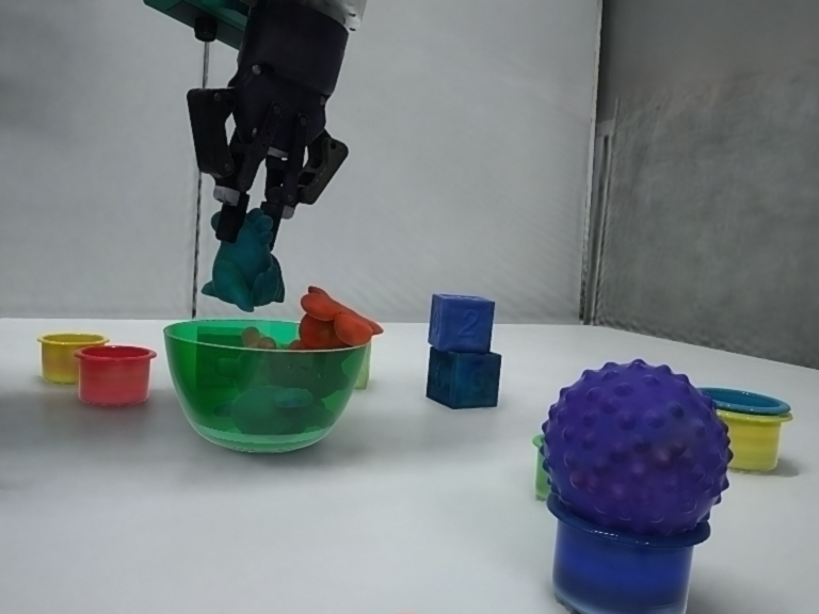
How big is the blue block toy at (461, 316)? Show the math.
Real size ~ 5.9 cm
Opposite edges: (459, 351), (463, 295)
Apparent size = sqrt((463 - 459)**2 + (351 - 295)**2) = 56 px
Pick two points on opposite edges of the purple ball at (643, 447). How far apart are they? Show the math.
Real size ~ 8.1 cm
Opposite edges: (543, 433), (731, 460)
Apparent size = sqrt((731 - 543)**2 + (460 - 433)**2) = 190 px
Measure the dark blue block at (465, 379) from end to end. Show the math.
Real size ~ 7.4 cm
Opposite edges: (427, 376), (499, 383)
Apparent size = sqrt((499 - 427)**2 + (383 - 376)**2) = 72 px
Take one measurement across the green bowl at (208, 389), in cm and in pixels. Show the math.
Real size ~ 12.7 cm
Opposite edges: (174, 386), (355, 386)
Apparent size = 355 - 174 = 181 px
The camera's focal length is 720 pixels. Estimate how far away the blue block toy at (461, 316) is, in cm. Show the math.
Depth = focal length * real size / apparent size = 720 * 5.9 / 56 = 75.9 cm
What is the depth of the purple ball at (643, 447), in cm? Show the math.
Depth = focal length * real size / apparent size = 720 * 8.1 / 190 = 30.7 cm
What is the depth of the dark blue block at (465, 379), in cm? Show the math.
Depth = focal length * real size / apparent size = 720 * 7.4 / 72 = 74.0 cm
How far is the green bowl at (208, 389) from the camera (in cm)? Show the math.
Depth = focal length * real size / apparent size = 720 * 12.7 / 181 = 50.5 cm
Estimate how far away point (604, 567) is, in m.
0.316
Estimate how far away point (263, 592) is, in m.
0.324
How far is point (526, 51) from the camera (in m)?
1.461
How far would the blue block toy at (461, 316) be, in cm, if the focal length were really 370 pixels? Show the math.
Depth = focal length * real size / apparent size = 370 * 5.9 / 56 = 39.0 cm
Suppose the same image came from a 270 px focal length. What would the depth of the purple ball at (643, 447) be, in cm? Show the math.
Depth = focal length * real size / apparent size = 270 * 8.1 / 190 = 11.5 cm
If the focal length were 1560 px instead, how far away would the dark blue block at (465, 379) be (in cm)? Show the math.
Depth = focal length * real size / apparent size = 1560 * 7.4 / 72 = 160.3 cm
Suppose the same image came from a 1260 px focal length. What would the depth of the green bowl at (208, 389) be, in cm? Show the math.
Depth = focal length * real size / apparent size = 1260 * 12.7 / 181 = 88.4 cm
